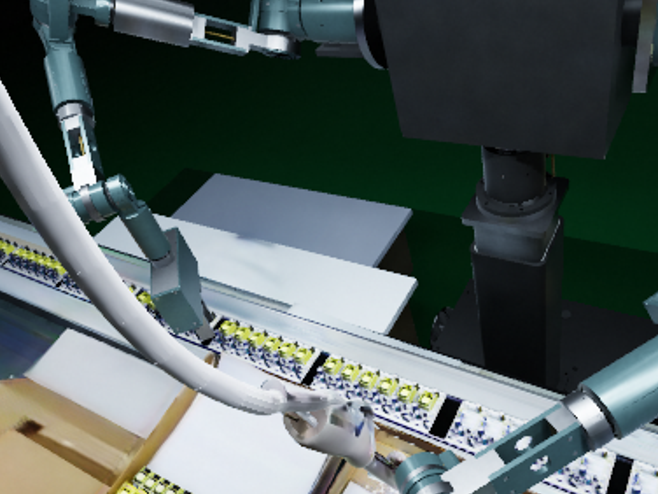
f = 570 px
Q: The circuit board panel @ x=419, y=416 — depth?
(a) 18.6 in
(b) 33.0 in
(c) 58.4 in
A: b
Q: Estimate depth: the brown cardboard tray @ x=161, y=426.
(a) 56.7 in
(b) 34.9 in
(c) 92.1 in
A: b
Q: Could you check if the spot at x=648, y=333 is closer to the camera than 110 in?
(a) Yes
(b) No
A: a
Q: How far is the spot at x=543, y=111 from where the picture was taken?
(a) 18.8 in
(b) 48.6 in
(c) 30.3 in
A: c
Q: Assess if the spot at x=413, y=265 is at a larger distance from the camera than the spot at x=436, y=97.
(a) No
(b) Yes
A: b
Q: Can you tell if the spot at x=585, y=55 is closer to the camera than the spot at x=20, y=449?
(a) No
(b) Yes
A: b
Q: Estimate how far from the lens the spot at x=56, y=104 is.
(a) 69.5 in
(b) 32.4 in
A: b
